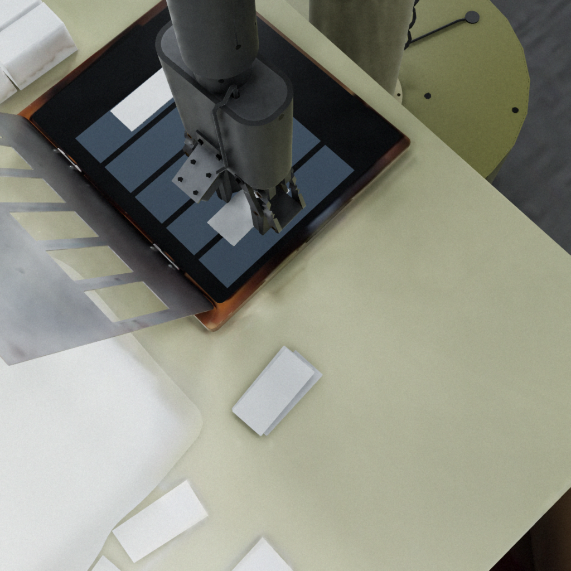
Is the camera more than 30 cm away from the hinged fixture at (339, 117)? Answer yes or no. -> yes
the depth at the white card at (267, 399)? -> 60.3 cm
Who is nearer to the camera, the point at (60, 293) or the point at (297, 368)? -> the point at (60, 293)
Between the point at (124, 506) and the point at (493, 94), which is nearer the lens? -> the point at (124, 506)
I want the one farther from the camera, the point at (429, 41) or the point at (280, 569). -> the point at (429, 41)
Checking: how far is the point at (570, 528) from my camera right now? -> 113.4 cm
